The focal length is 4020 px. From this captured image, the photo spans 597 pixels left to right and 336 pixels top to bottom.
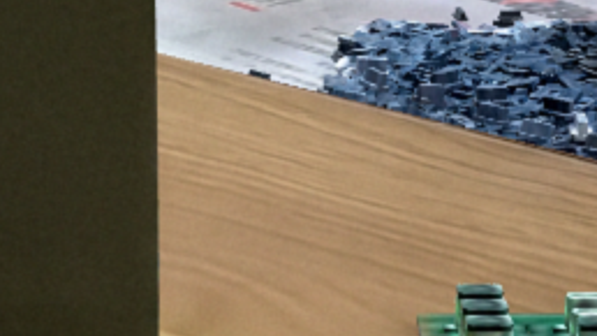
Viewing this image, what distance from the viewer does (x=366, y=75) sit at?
860 mm

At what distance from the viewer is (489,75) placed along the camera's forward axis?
879 mm

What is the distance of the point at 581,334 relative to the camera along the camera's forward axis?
2.115ft

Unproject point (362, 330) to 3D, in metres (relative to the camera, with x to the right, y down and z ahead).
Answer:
(0.011, 0.027, 0.672)

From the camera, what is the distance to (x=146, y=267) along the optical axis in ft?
1.32

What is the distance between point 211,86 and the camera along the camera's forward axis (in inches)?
31.63

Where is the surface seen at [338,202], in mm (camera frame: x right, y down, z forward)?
(7, 6, 736)

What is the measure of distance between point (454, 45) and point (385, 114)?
0.12 meters

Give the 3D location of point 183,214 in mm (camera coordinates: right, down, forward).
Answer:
(-21, 8, 727)

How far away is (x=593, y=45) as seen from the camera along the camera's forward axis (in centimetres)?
90.3

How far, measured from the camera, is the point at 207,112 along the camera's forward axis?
787 millimetres

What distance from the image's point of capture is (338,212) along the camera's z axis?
731mm

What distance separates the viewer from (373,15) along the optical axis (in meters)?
0.94
